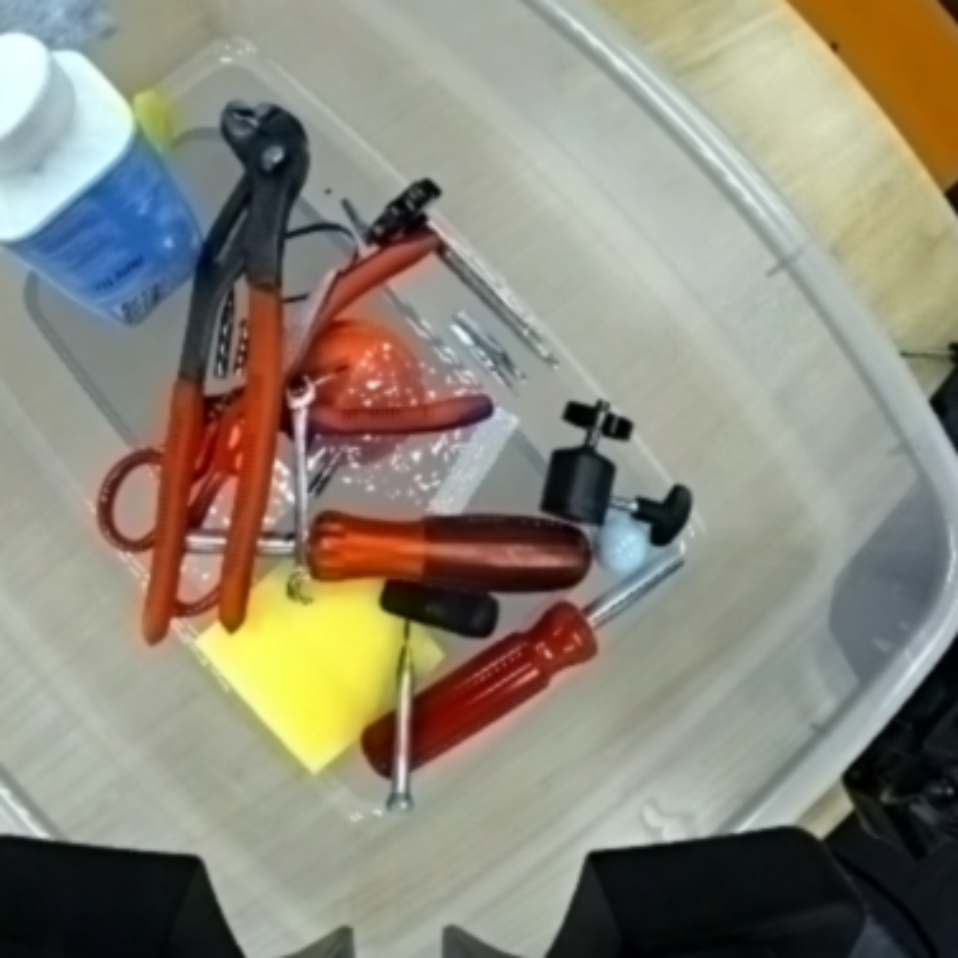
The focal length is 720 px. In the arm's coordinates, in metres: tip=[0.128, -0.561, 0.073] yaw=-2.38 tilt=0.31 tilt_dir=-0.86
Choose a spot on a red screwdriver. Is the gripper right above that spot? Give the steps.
Red screwdriver: at (471, 700)
Where the gripper would land: (391, 754)
Error right in the picture: about 0.032 m
Error up in the picture: about 0.022 m
Picture right, in the arm's axes = (cos(yaw), sin(yaw)) = (cos(-2.38), sin(-2.38)) = (-0.724, -0.690)
Picture up, in the arm's axes = (-sin(yaw), cos(yaw)) = (0.690, -0.724)
Move = error right * picture right + error up * picture up = 0.032 * (-0.724, -0.690) + 0.022 * (0.690, -0.724) = (-0.008, -0.038) m
Target = tip + move = (0.128, -0.561) + (-0.008, -0.038) = (0.120, -0.599) m
Length of the move = sqrt((-0.008)^2 + (-0.038)^2) = 0.039 m
Lined up (within 0.02 m)? 0.039 >= 0.02, so no
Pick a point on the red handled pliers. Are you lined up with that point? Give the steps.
Red handled pliers: at (275, 158)
Where the gripper would land: (391, 754)
Error right in the picture: about -0.044 m
Error up in the picture: about 0.247 m
Picture right, in the arm's axes = (cos(yaw), sin(yaw)) = (cos(-2.38), sin(-2.38)) = (-0.724, -0.690)
Picture up, in the arm's axes = (-sin(yaw), cos(yaw)) = (0.690, -0.724)
Move = error right * picture right + error up * picture up = -0.044 * (-0.724, -0.690) + 0.247 * (0.690, -0.724) = (0.202, -0.148) m
Target = tip + move = (0.128, -0.561) + (0.202, -0.148) = (0.330, -0.709) m
Length of the move = sqrt(0.202^2 + (-0.148)^2) = 0.250 m
Lined up (within 0.02 m)? 0.250 >= 0.02, so no
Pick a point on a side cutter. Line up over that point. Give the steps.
Side cutter: at (410, 420)
Where the gripper would land: (391, 754)
Error right in the picture: about 0.010 m
Error up in the picture: about 0.130 m
Picture right, in the arm's axes = (cos(yaw), sin(yaw)) = (cos(-2.38), sin(-2.38)) = (-0.724, -0.690)
Picture up, in the arm's axes = (-sin(yaw), cos(yaw)) = (0.690, -0.724)
Move = error right * picture right + error up * picture up = 0.010 * (-0.724, -0.690) + 0.130 * (0.690, -0.724) = (0.082, -0.101) m
Target = tip + move = (0.128, -0.561) + (0.082, -0.101) = (0.210, -0.662) m
Length of the move = sqrt(0.082^2 + (-0.101)^2) = 0.130 m
Lined up to begin with (within 0.02 m)? 0.130 >= 0.02, so no
